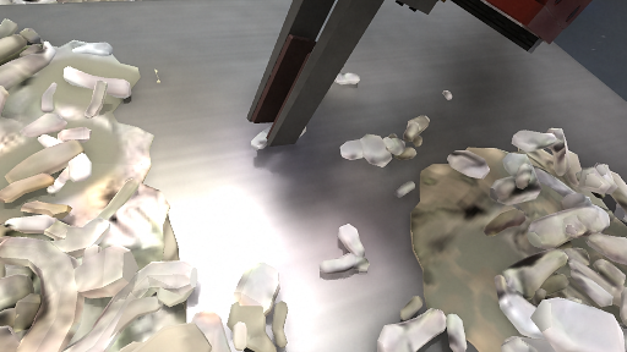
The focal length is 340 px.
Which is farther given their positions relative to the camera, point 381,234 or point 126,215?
point 381,234

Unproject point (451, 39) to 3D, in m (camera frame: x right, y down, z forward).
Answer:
(0.134, -0.133, 0.329)

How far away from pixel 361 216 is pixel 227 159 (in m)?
0.09

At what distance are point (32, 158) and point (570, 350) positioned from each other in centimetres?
23.8

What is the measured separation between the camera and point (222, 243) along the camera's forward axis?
168 millimetres

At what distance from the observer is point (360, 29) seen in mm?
157

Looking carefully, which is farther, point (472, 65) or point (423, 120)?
point (472, 65)

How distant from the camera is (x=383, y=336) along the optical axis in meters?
0.14

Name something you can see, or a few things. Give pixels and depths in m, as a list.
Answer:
- mushroom (260,281): 0.147 m

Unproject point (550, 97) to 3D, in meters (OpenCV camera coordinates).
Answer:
(0.209, -0.070, 0.298)

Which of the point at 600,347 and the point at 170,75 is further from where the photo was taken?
the point at 170,75

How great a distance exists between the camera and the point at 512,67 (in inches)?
12.47

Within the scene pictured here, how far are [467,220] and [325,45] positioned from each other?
12.4 centimetres

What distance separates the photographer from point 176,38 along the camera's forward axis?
0.845 ft

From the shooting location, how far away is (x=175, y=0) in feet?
0.94

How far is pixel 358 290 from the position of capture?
0.543 ft

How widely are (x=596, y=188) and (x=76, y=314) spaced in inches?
9.06

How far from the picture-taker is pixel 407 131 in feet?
0.63
